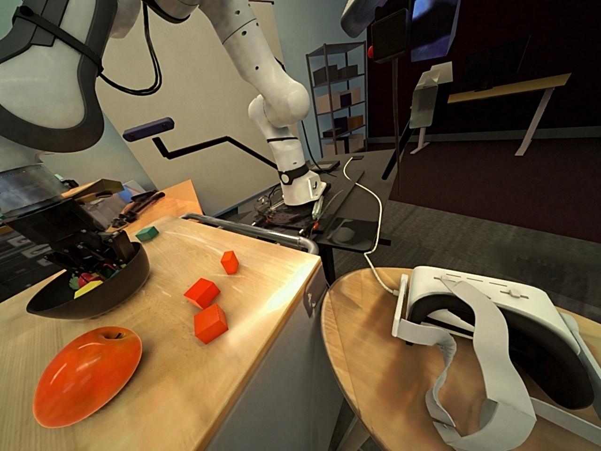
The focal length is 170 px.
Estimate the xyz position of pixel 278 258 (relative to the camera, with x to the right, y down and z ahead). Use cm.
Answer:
(-4.4, 6.5, 34.6)

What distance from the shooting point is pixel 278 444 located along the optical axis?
297mm

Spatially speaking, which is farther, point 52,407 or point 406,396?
point 406,396

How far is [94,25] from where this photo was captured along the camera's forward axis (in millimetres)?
231

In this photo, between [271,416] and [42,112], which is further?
[271,416]

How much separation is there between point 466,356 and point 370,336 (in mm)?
131

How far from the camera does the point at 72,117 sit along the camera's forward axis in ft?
0.71

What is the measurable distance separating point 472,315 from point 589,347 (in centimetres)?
14.6

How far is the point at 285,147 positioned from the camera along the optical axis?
611mm

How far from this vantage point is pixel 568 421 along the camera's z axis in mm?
170

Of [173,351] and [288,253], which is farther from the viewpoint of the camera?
[288,253]

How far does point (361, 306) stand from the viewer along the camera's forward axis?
0.34m

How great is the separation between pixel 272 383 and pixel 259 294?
124 millimetres

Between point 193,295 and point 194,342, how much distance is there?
0.07 m

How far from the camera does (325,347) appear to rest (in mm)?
288

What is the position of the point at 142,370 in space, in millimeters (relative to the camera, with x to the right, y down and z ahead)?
(-207, 190, 229)

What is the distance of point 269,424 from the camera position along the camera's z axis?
0.872ft
